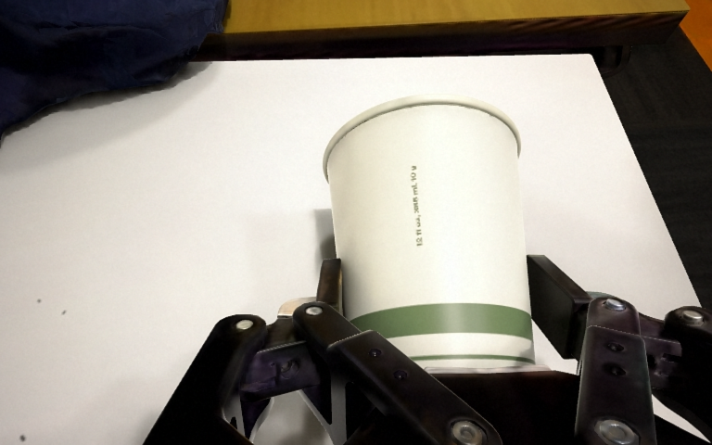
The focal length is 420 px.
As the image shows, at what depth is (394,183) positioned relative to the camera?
0.478 ft

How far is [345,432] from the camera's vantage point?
0.099m

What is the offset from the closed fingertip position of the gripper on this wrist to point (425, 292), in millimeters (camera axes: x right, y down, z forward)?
(-8, 2, -42)

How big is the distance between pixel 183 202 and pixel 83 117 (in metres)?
0.102

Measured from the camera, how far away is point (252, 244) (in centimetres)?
22.4

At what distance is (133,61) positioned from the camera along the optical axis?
25.8cm

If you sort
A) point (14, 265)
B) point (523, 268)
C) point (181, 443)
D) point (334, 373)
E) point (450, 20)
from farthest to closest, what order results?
1. point (450, 20)
2. point (14, 265)
3. point (523, 268)
4. point (334, 373)
5. point (181, 443)

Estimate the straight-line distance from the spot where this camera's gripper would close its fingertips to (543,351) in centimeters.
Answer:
7.4

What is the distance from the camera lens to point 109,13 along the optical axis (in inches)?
8.77

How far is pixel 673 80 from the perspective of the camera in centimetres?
129.3

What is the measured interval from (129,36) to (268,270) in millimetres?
163

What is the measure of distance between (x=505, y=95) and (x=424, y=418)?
0.250 metres

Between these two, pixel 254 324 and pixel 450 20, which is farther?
pixel 450 20

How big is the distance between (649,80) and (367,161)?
1.516 m

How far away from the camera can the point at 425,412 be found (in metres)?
0.076

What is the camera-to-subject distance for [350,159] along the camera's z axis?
16.2 centimetres

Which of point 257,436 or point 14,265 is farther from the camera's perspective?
point 14,265

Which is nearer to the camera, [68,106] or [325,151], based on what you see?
[325,151]

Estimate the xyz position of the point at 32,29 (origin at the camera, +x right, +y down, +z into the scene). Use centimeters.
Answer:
(-16.7, -10.0, 21.5)

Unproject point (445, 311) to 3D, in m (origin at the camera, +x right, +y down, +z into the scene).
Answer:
(0.027, 0.027, 0.127)

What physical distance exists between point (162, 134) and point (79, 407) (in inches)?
6.19

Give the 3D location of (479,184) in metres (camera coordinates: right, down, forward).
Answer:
(0.043, -0.013, 0.144)

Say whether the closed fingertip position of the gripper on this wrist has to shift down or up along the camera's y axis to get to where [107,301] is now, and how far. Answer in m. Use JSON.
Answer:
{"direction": "down", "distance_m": 0.019}

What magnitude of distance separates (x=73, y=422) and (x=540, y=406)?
0.194 m

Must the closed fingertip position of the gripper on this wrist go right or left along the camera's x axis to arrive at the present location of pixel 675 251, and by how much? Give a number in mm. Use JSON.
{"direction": "right", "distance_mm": 139}

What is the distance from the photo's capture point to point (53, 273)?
216 mm

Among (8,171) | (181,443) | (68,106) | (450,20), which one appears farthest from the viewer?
(450,20)
